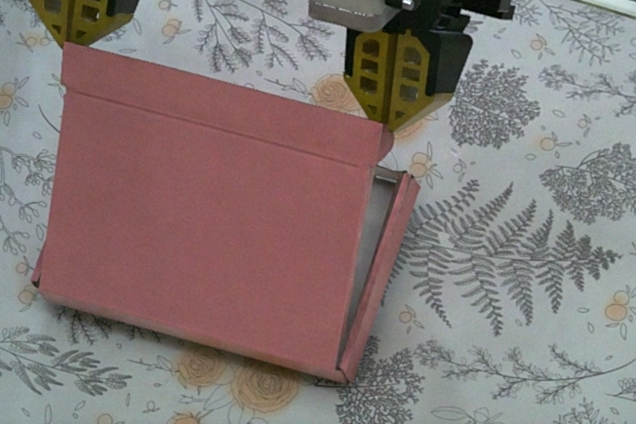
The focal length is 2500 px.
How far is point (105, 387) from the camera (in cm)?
149.4
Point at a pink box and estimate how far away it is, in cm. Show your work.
Pixel: (268, 194)
Endpoints: (54, 172), (394, 261)
Size in the image = sqrt((394 - 54)^2 + (261 - 172)^2) = 351 px
True size ≈ 20.8 cm
Depth = focal length * true size / size in the image = 2500 * 20.8 / 351 = 148.1 cm
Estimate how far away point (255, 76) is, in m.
1.593
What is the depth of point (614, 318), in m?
1.488
